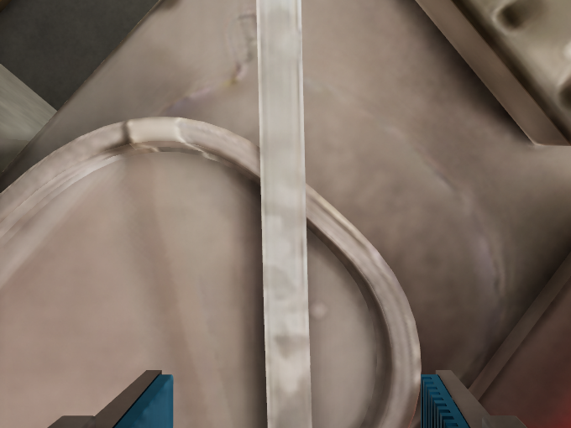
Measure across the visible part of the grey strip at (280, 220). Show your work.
Actual size ~ 1.3 cm
Opposite edges: (262, 221), (306, 220)
Size in pixels = sqrt((306 - 262)**2 + (221 - 220)**2) = 44 px
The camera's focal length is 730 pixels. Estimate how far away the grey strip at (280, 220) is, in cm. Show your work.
Distance = focal length * actual size / size in pixels = 730 * 1.3 / 44 = 21.6 cm
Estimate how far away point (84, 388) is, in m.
0.223
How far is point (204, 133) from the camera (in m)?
0.211
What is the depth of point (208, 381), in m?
0.222
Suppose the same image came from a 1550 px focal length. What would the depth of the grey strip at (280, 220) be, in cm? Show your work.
Distance = focal length * actual size / size in pixels = 1550 * 1.3 / 44 = 45.8 cm
